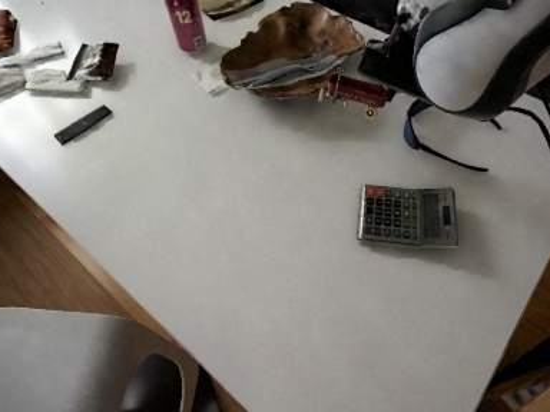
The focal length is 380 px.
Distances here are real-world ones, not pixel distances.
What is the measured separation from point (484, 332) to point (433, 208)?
188 mm

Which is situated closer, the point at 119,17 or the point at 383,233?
the point at 383,233

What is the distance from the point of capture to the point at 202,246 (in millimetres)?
579

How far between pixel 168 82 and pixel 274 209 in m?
0.387

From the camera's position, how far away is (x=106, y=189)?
2.128ft

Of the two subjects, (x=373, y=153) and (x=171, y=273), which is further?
(x=373, y=153)

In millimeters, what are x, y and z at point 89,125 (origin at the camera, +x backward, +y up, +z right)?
(-728, 152, -346)

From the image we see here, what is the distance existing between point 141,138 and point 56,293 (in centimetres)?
91.8

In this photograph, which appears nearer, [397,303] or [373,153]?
[397,303]

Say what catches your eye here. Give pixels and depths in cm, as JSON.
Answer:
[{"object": "long grey plastic packaging", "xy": [287, 67], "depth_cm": 71.2}, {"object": "red toy wagon", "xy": [351, 92], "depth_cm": 58.5}, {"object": "dark small packet", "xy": [103, 65], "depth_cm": 78.9}, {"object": "dark grey calculator", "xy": [411, 218], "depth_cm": 56.5}, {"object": "dark sunglasses", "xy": [413, 140], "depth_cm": 63.2}]

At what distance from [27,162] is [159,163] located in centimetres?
23.4

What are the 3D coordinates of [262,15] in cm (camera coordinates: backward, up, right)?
(-90.9, 46.1, -2.8)

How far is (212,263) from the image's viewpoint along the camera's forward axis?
562 millimetres

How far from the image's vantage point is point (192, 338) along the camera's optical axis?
50.6 centimetres

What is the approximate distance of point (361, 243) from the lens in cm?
56.4

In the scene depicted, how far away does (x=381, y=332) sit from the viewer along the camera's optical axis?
0.492 meters

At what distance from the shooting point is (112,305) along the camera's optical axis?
130.9 cm

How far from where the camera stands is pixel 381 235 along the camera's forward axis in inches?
21.81
